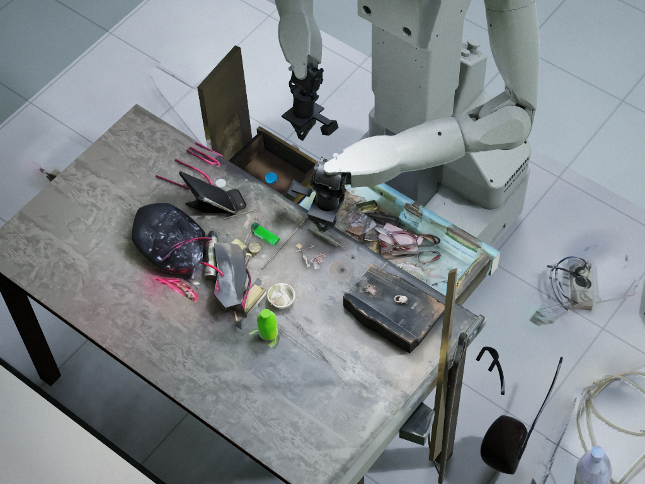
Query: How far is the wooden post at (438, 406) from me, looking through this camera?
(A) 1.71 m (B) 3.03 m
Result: (B)
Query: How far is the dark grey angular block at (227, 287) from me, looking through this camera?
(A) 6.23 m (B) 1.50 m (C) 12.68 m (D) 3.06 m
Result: (D)
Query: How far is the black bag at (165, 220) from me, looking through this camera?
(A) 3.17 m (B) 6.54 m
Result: (A)
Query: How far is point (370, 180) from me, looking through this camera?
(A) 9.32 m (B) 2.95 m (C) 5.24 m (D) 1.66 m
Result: (B)
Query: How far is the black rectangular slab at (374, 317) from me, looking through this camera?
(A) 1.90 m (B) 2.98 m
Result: (B)
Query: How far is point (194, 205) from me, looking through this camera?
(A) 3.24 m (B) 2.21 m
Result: (A)
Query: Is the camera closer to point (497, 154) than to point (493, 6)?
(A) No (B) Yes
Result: (A)
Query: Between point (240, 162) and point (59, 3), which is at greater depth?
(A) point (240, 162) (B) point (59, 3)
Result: (B)
